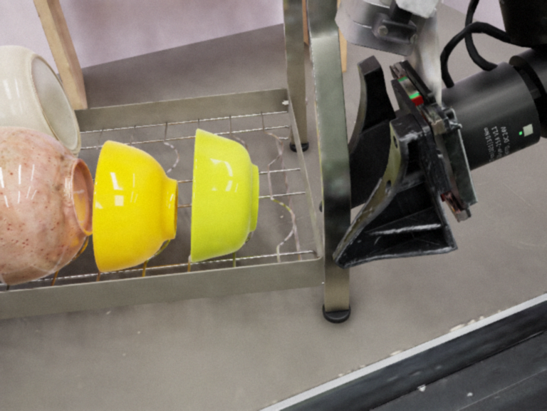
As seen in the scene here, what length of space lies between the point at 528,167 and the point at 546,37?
1.082 ft

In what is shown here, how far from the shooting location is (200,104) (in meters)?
0.623

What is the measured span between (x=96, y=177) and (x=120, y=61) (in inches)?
22.40

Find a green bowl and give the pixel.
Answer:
(233, 189)

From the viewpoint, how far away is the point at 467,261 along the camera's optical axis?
493 mm

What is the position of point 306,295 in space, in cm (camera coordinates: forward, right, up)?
(47.6, 3.0, -8.1)

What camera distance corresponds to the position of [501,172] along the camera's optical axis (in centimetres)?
59.2

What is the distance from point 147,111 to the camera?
0.623 m

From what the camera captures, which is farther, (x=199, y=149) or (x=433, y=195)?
(x=199, y=149)

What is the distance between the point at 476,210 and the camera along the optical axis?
0.547m

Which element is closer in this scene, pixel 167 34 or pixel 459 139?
pixel 459 139

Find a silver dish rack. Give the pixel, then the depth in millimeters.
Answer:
[329, 153], 364 millimeters

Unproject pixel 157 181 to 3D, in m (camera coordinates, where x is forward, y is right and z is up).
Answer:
(0.432, -0.094, 0.019)

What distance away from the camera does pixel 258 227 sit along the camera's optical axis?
1.809 feet

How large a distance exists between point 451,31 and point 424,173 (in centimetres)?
69.0

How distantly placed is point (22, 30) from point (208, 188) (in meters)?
0.624

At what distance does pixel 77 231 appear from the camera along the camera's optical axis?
16.94 inches

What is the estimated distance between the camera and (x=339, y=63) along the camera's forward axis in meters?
0.354

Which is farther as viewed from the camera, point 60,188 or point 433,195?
point 60,188
